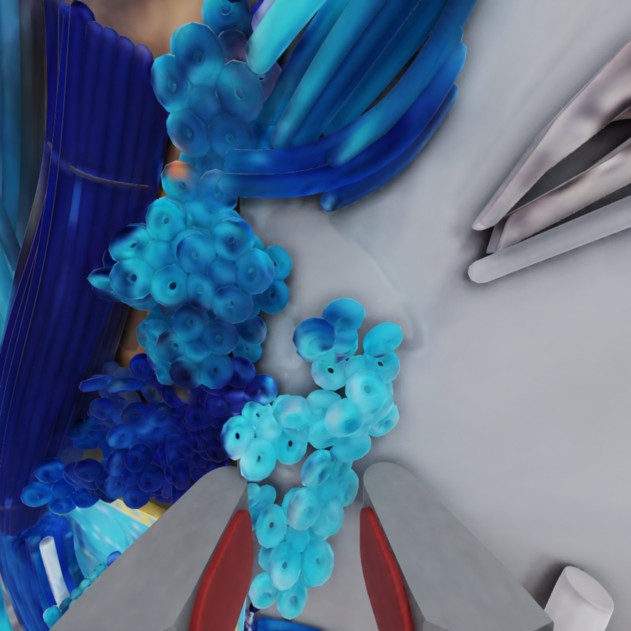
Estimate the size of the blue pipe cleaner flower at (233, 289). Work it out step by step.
True size: about 3.1 cm
Opposite edges: (212, 235), (245, 319)
Apparent size = sqrt((245 - 212)^2 + (319 - 235)^2) = 90 px
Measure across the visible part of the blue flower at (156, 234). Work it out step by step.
True size: about 3.6 cm
Opposite edges: (142, 298), (165, 198)
Apparent size = sqrt((165 - 142)^2 + (298 - 198)^2) = 103 px
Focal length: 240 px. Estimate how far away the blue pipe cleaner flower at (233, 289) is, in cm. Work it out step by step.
Distance = focal length * true size / apparent size = 240 * 3.1 / 90 = 8.3 cm
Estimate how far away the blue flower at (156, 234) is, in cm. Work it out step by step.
Distance = focal length * true size / apparent size = 240 * 3.6 / 103 = 8.4 cm
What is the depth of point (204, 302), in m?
0.086
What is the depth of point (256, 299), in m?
0.096
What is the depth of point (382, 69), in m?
0.067
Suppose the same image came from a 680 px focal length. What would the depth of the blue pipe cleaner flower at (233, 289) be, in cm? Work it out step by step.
Distance = focal length * true size / apparent size = 680 * 3.1 / 90 = 23.4 cm
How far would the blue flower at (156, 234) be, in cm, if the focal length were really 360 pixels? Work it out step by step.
Distance = focal length * true size / apparent size = 360 * 3.6 / 103 = 12.6 cm
